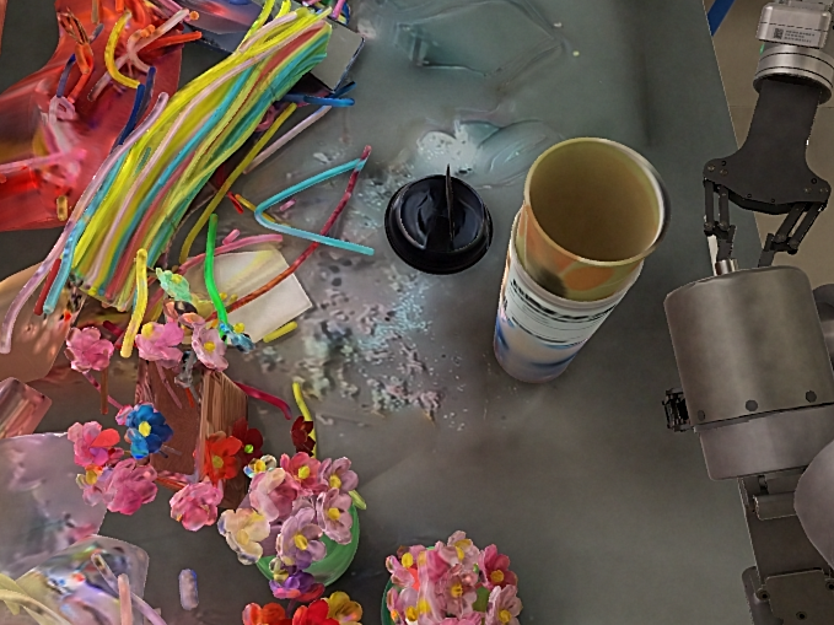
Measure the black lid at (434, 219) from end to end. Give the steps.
Real size: about 8.5 cm
Endpoints: (415, 180), (461, 272)
Size in the image = sqrt((461 - 415)^2 + (272 - 180)^2) = 103 px
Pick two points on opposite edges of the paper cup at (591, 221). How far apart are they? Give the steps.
Real size: about 8.3 cm
Endpoints: (531, 166), (638, 265)
Size in the image = sqrt((638 - 531)^2 + (265 - 166)^2) = 146 px
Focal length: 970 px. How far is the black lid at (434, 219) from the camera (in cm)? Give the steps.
Distance from the camera = focal length * real size / size in the image = 970 * 8.5 / 103 = 80.0 cm
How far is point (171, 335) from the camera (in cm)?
60.3
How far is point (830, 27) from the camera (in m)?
0.72
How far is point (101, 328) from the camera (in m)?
0.71
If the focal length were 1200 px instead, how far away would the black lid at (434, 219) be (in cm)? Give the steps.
Distance from the camera = focal length * real size / size in the image = 1200 * 8.5 / 103 = 99.0 cm
